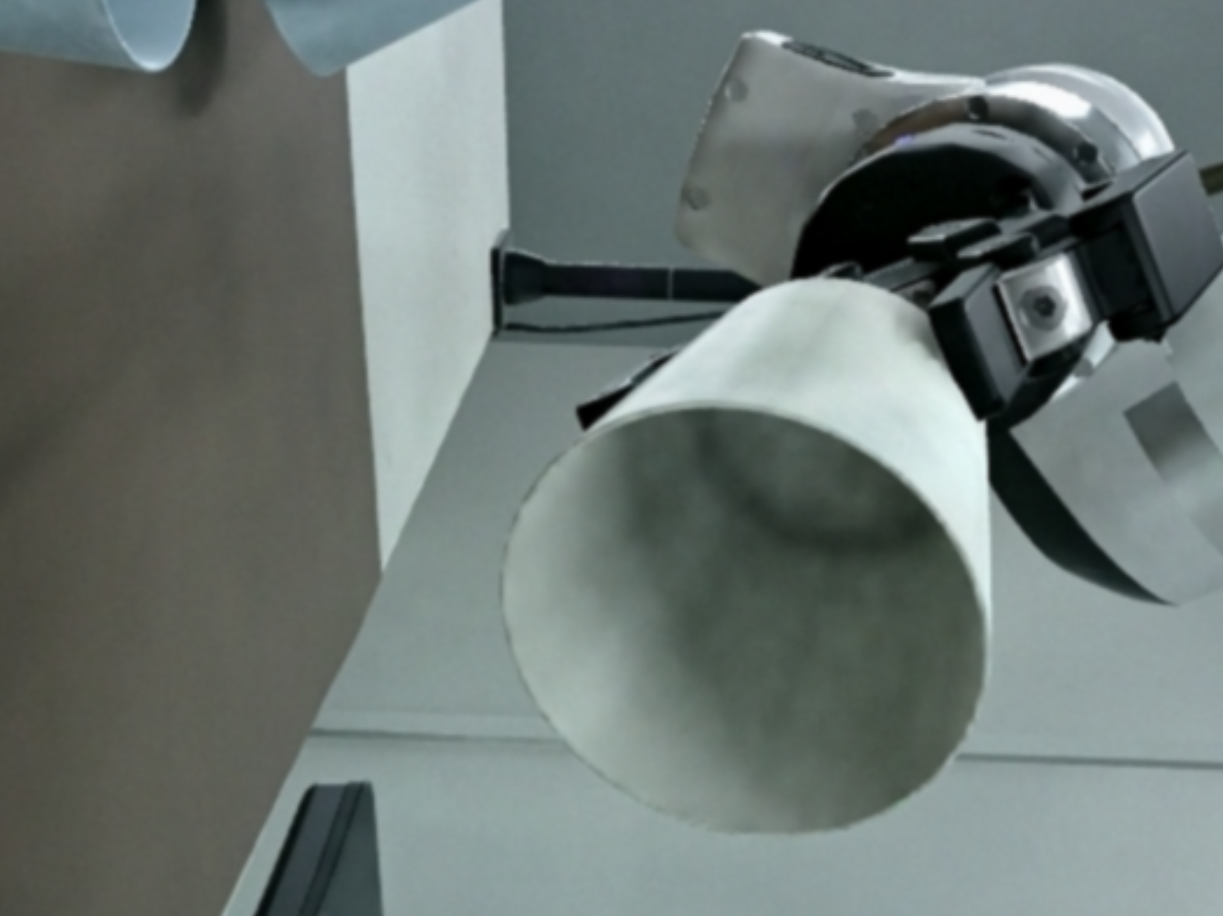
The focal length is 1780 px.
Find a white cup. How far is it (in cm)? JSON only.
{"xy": [831, 454], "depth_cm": 34.2}
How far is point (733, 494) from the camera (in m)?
0.350
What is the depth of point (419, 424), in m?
1.187
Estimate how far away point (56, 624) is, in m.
0.604
